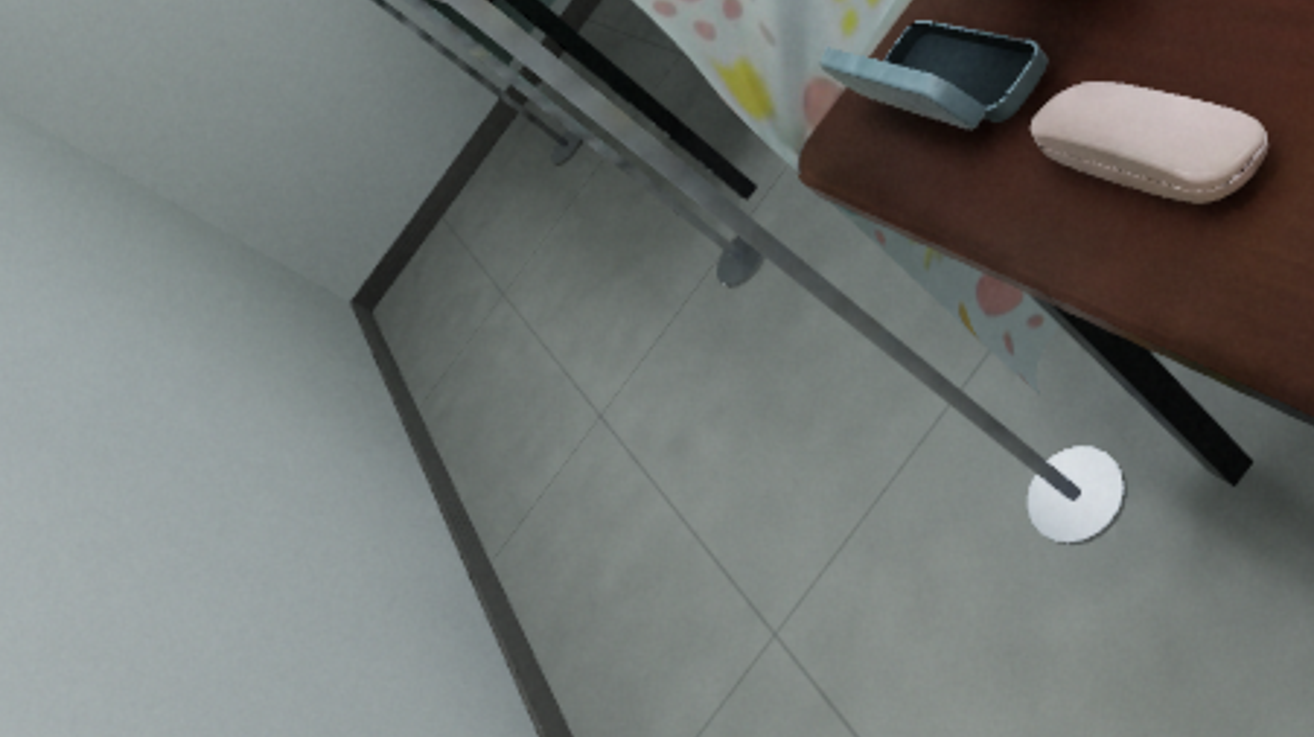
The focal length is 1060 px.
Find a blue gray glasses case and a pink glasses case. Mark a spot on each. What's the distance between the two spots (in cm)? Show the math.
Blue gray glasses case: pixel (983, 77), depth ≈ 82.2 cm
Pink glasses case: pixel (1190, 147), depth ≈ 60.8 cm
Offset in the image plane ≈ 11.5 cm
Depth offset = 82.2 − 60.8 = 21.4 cm
Total distance = √(offset in the image plane² + depth offset²) = √(11.5² + 21.4²) = 24.3 cm
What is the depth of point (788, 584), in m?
1.738
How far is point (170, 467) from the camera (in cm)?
183.4
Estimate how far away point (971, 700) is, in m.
1.409
